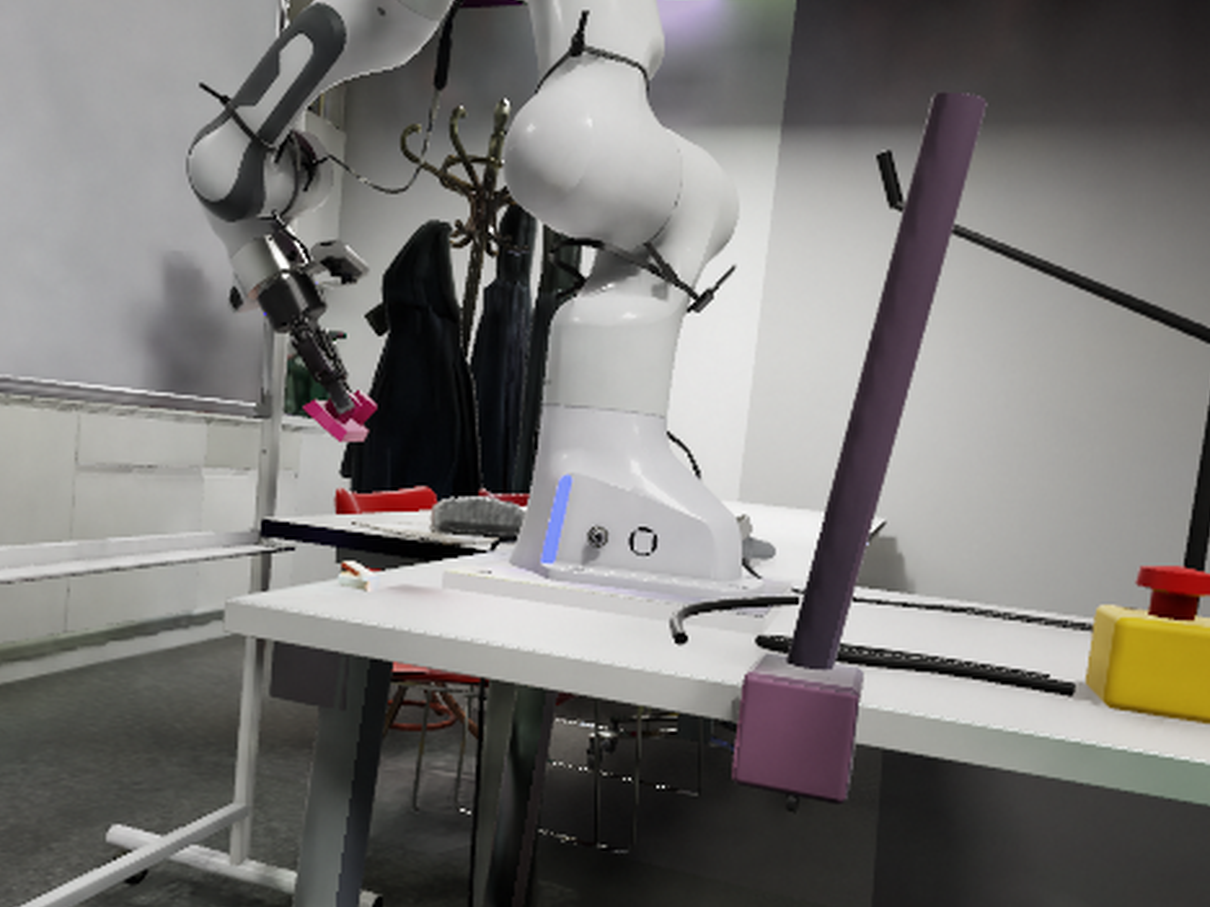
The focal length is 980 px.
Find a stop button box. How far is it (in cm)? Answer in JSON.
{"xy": [1123, 670], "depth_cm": 56.4}
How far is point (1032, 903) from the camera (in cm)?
212.6
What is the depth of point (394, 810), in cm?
228.5
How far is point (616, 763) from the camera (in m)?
2.802
